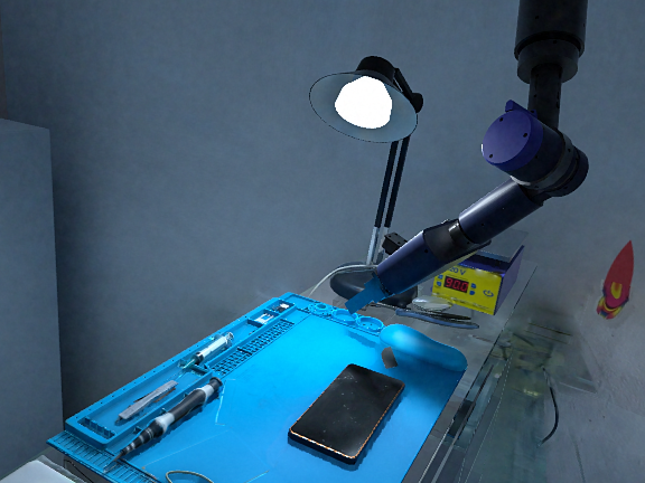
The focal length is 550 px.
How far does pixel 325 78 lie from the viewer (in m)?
0.68

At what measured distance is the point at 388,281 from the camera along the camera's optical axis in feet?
2.23

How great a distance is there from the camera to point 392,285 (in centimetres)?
67.7

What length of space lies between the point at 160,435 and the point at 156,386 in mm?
92

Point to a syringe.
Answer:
[204, 354]

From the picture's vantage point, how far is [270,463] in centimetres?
51.1

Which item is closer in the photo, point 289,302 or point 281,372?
point 281,372

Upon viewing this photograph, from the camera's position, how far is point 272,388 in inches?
24.68

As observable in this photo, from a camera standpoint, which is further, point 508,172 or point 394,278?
point 394,278

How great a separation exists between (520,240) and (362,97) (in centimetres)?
44.4

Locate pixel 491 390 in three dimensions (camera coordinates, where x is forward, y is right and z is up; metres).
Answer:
(1.074, 0.323, -0.288)

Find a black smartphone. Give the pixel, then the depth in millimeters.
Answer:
(311,444), 535 millimeters

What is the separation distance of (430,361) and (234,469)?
0.32m

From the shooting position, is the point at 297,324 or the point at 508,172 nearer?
the point at 508,172

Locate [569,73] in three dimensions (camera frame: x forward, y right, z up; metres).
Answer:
(0.615, 0.269, 0.184)

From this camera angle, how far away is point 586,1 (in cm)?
61.5

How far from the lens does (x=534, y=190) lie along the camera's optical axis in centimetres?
61.7

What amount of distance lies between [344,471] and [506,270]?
1.638ft

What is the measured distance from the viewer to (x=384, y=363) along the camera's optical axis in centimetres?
70.7
